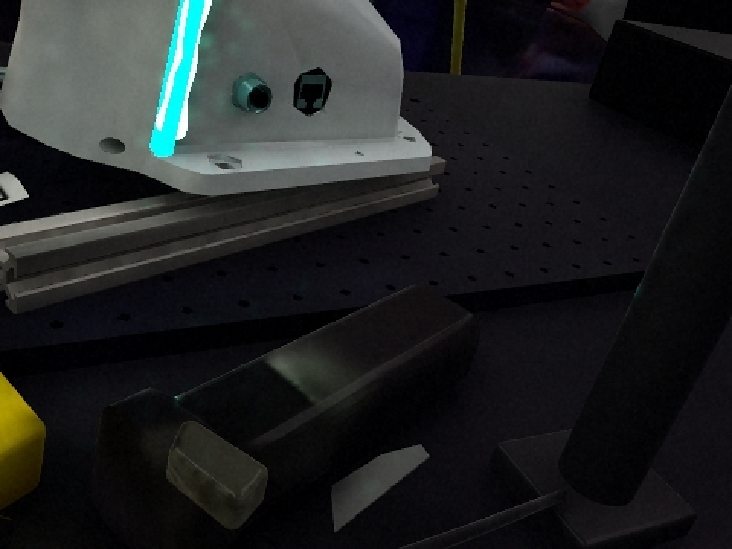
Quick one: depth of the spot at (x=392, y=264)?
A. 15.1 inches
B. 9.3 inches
A

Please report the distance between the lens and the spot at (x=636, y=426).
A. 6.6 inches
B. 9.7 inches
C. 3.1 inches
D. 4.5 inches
B

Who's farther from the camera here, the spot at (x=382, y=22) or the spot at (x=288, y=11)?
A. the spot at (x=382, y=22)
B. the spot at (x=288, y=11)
A

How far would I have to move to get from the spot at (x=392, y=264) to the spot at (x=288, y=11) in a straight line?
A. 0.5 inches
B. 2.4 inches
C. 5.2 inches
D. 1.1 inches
C

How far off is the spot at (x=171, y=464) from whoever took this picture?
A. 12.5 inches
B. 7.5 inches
B

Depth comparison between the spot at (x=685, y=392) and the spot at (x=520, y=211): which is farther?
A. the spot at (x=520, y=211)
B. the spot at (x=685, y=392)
A

